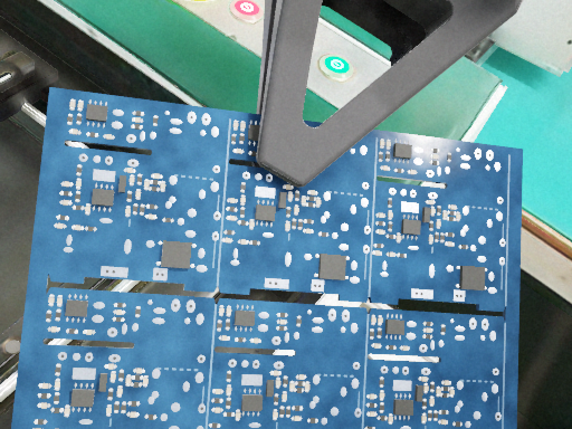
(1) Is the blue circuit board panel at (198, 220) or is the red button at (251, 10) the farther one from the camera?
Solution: The red button
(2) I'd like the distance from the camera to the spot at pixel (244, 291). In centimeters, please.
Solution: 17.8 cm
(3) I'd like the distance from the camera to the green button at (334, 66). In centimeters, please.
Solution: 41.0 cm
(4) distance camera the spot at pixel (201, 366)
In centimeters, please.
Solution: 17.3 cm
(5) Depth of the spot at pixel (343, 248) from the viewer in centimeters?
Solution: 18.6 cm
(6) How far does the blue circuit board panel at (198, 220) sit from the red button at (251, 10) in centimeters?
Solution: 28.1 cm
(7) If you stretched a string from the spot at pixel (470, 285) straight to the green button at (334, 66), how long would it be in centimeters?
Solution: 24.4 cm
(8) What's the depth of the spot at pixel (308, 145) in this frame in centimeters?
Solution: 17.9 cm
